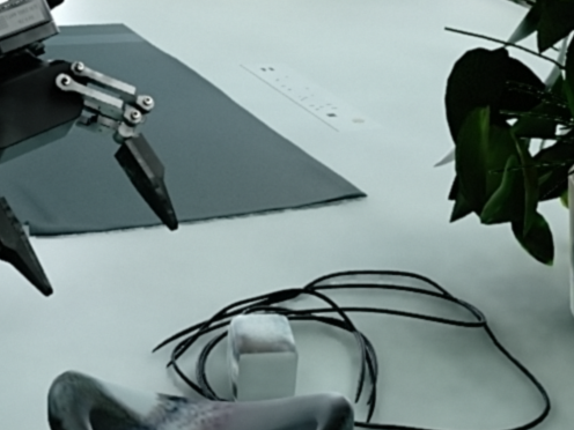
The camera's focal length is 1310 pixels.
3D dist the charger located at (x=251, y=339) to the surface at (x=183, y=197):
390 mm
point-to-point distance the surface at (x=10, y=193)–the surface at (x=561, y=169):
514 mm
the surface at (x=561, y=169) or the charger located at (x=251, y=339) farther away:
The surface at (x=561, y=169)
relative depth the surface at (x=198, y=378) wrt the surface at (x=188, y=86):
-714 mm
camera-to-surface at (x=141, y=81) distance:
1632 mm
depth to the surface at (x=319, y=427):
740 mm
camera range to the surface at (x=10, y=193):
1253 mm
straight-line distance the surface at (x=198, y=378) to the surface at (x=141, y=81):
778 mm
